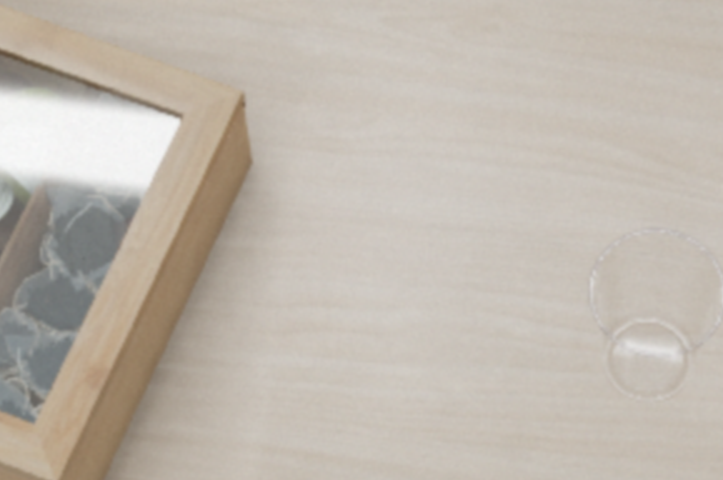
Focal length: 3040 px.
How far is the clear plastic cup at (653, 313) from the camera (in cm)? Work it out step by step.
True size ≈ 6.5 cm
Endpoints: (590, 279), (705, 341)
Size in pixels = sqrt((705 - 590)^2 + (341 - 279)^2) = 131 px
Distance from the camera = focal length * true size / size in pixels = 3040 * 6.5 / 131 = 150.8 cm
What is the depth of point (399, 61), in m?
1.69
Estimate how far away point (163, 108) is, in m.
1.58
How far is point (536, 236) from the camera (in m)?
1.64
